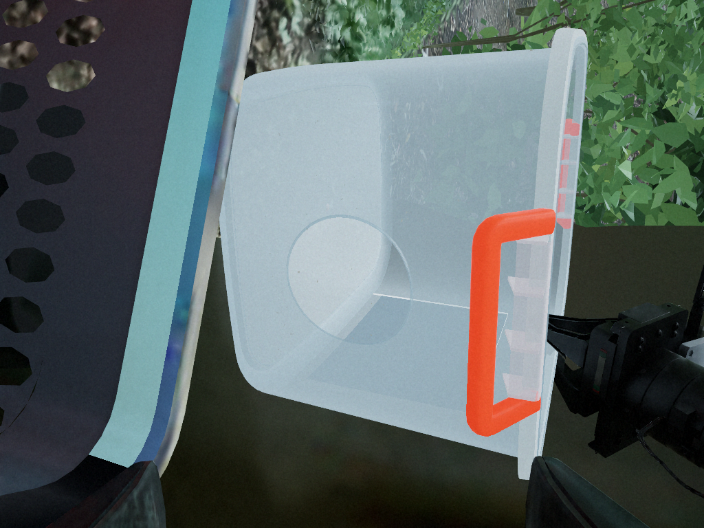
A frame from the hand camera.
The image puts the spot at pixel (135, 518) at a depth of 8.3 cm.
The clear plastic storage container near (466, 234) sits 26.0 cm from the camera.
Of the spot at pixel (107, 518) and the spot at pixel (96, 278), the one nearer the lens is the spot at pixel (107, 518).
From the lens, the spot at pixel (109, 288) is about 24.0 cm away.
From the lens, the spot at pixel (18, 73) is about 27.4 cm away.
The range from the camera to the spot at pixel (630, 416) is 39.4 cm.
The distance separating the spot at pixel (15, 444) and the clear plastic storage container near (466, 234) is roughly 19.7 cm.
